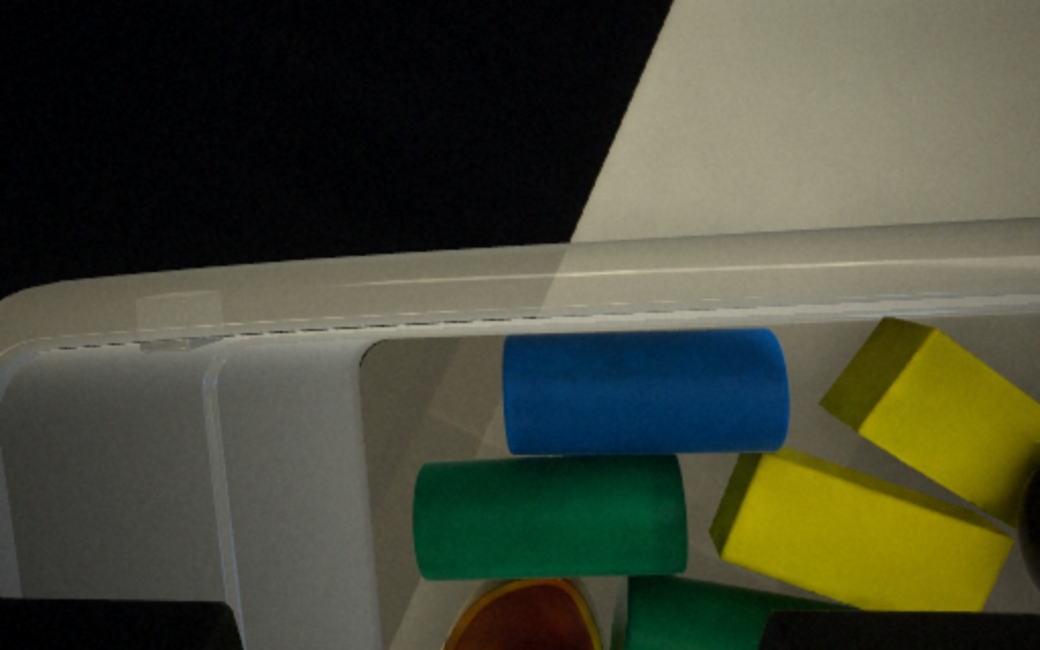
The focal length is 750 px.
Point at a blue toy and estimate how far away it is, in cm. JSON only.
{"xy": [575, 393], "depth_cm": 16.4}
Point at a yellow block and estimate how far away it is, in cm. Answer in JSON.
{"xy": [973, 405], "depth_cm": 16.7}
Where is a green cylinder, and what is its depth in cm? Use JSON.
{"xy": [460, 506], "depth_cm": 17.1}
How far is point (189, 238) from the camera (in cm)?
97.1
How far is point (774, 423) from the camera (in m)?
0.161
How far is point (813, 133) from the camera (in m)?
0.184
